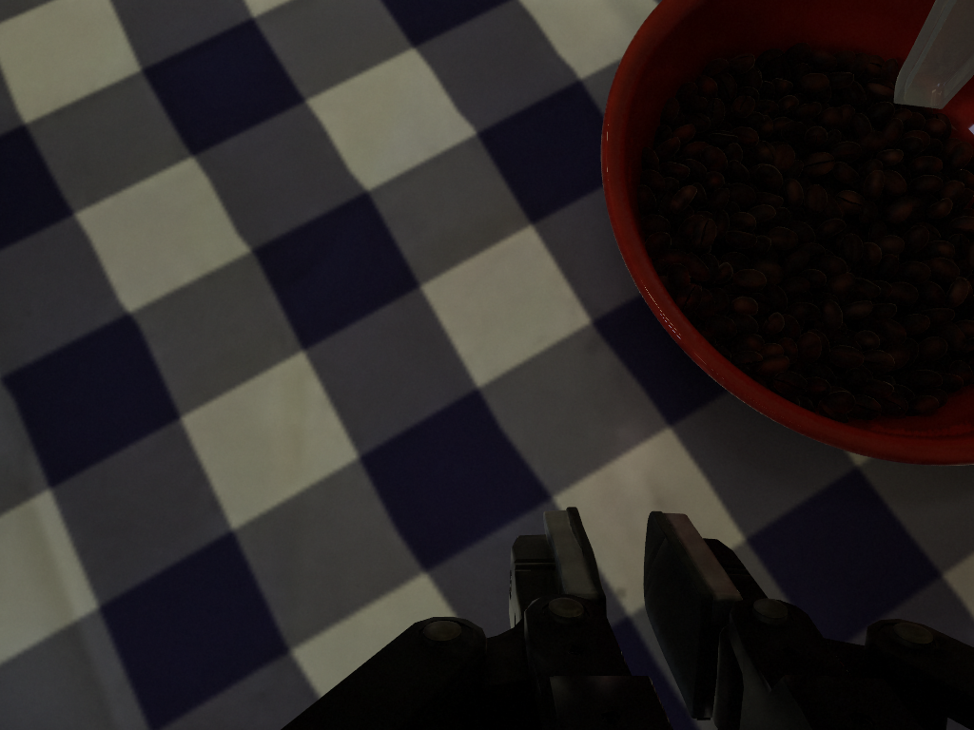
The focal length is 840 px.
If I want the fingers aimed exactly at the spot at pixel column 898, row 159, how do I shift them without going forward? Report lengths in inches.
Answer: 4.4 inches to the right, 3.0 inches up
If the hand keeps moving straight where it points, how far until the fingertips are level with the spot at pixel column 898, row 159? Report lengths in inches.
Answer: about 4.6 inches
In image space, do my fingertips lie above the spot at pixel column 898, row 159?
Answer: no
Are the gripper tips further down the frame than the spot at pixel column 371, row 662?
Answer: no
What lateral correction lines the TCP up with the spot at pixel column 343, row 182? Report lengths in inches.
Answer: 2.7 inches to the left
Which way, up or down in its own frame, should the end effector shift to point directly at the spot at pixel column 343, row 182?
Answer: up
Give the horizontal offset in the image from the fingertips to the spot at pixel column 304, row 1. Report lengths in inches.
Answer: 3.3 inches to the left
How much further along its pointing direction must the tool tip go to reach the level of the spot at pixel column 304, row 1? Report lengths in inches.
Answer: about 6.9 inches
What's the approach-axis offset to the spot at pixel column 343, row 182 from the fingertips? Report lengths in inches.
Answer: about 5.5 inches
